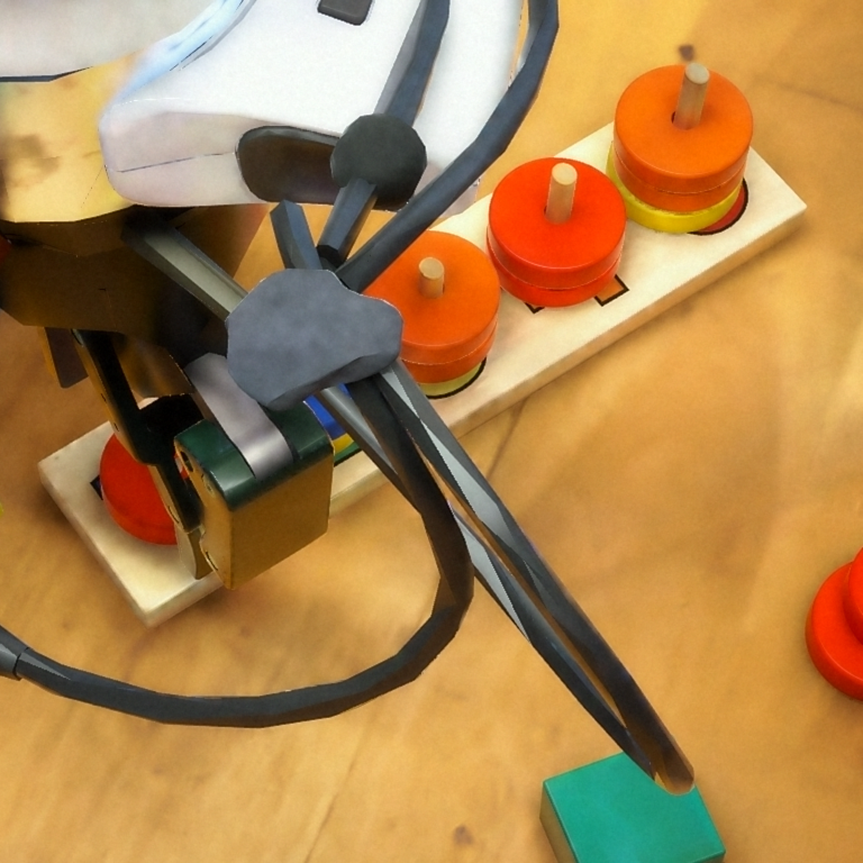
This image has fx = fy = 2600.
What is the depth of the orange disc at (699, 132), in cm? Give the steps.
Actual size ≈ 3.6 cm
Edge pixels: (614, 116), (750, 142)
Size in the image = √((750 − 614)² + (142 − 116)²) = 138 px
Distance from the camera = focal length × actual size ÷ size in the image = 2600 × 3.6 ÷ 138 = 67.8 cm
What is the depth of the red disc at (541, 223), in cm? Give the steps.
Actual size ≈ 3.6 cm
Edge pixels: (487, 223), (625, 223)
Size in the image = 625 − 487 = 138 px
Distance from the camera = focal length × actual size ÷ size in the image = 2600 × 3.6 ÷ 138 = 67.8 cm
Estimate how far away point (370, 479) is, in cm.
67.4
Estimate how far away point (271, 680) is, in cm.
65.9
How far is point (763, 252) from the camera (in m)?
0.716
